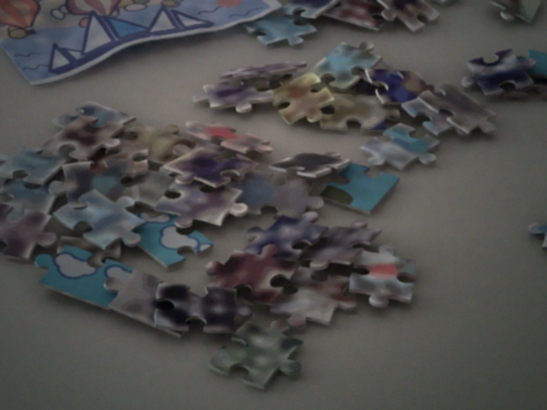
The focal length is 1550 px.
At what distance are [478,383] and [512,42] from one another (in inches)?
6.89

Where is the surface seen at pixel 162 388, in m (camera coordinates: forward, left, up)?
(0.364, 0.026, -0.043)

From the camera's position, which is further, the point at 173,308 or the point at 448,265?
the point at 448,265

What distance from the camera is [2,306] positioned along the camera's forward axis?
0.39 meters

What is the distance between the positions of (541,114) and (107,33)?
0.14 metres

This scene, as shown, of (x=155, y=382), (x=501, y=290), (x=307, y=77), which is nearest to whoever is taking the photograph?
(x=155, y=382)

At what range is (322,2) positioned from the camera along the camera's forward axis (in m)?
0.52

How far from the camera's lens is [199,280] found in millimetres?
399

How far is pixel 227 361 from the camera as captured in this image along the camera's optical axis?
1.211 ft

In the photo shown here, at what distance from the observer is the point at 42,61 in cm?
48.8

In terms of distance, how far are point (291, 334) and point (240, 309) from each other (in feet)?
0.05

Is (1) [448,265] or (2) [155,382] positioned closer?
(2) [155,382]

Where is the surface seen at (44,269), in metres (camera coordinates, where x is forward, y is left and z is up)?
(0.401, 0.059, -0.017)

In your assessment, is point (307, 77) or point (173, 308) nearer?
point (173, 308)

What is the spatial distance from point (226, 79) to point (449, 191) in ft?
0.29

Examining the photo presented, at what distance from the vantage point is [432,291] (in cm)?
39.9

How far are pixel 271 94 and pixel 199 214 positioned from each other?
6.8cm

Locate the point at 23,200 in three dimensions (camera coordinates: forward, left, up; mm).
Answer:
(422, 68, 1)

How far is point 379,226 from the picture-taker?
1.384 feet

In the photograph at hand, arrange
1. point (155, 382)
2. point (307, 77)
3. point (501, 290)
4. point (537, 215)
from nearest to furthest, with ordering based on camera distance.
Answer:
point (155, 382)
point (501, 290)
point (537, 215)
point (307, 77)

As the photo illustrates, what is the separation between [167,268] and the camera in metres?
0.40

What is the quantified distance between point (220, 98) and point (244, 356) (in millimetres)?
120

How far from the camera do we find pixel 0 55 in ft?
1.62
